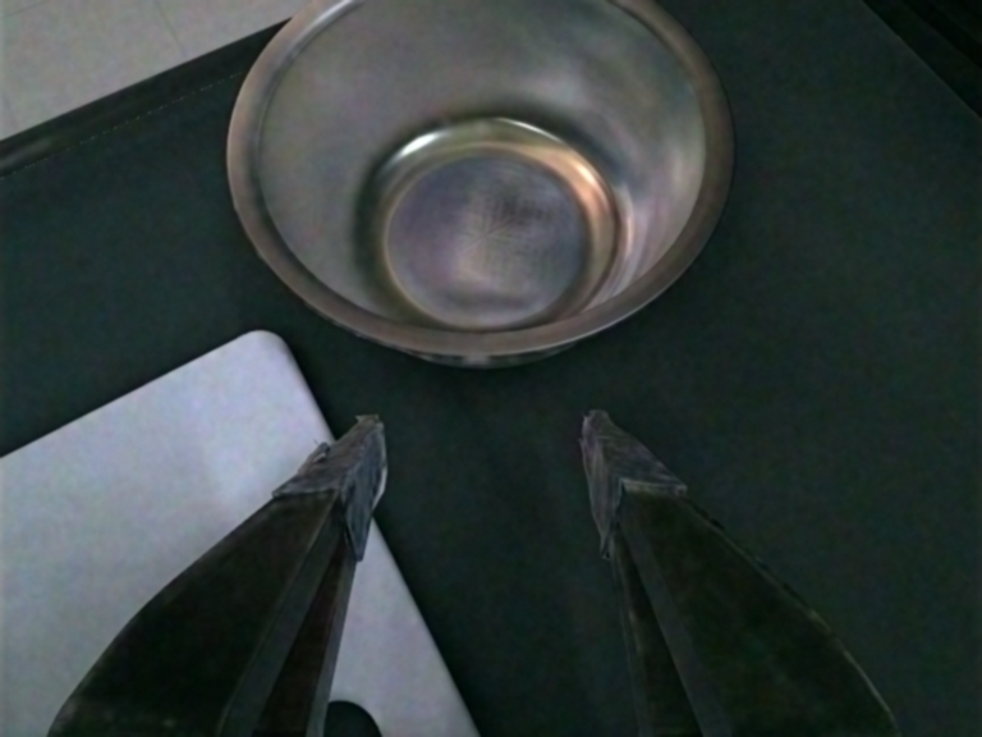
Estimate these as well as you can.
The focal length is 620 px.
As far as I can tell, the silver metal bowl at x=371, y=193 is 199 millimetres from the camera.
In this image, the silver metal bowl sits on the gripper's left.
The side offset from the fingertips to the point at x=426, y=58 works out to 18 millimetres left.
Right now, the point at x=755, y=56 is 179 millimetres from the gripper tips.
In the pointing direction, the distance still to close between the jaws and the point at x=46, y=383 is 35 millimetres.
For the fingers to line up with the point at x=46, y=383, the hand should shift 130 millimetres left.
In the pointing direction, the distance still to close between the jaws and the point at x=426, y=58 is 110 millimetres.
